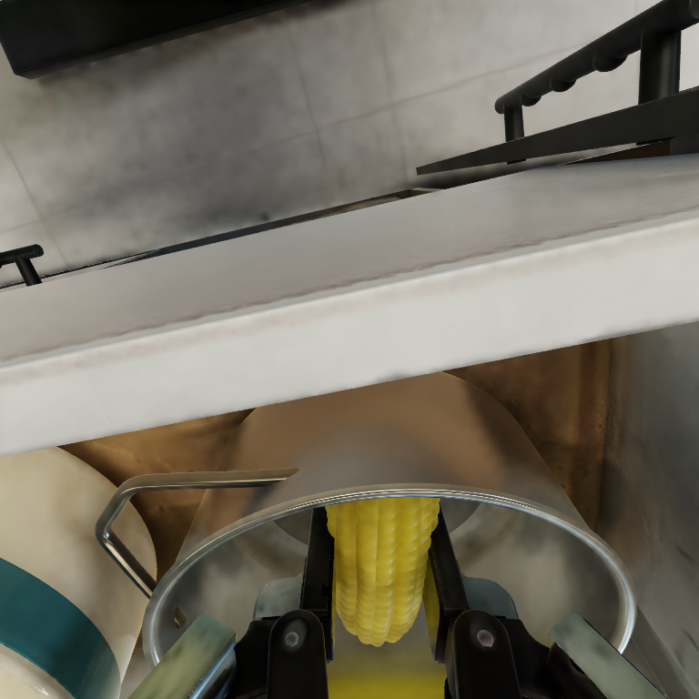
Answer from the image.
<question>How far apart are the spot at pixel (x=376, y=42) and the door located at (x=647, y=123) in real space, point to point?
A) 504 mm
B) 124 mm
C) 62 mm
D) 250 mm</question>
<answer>A) 504 mm</answer>
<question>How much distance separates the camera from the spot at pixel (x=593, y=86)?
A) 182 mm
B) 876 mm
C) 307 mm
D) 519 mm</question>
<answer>D) 519 mm</answer>
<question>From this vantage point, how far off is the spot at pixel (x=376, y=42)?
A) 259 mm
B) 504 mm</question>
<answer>B) 504 mm</answer>
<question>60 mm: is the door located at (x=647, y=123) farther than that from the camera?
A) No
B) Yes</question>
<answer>B) Yes</answer>
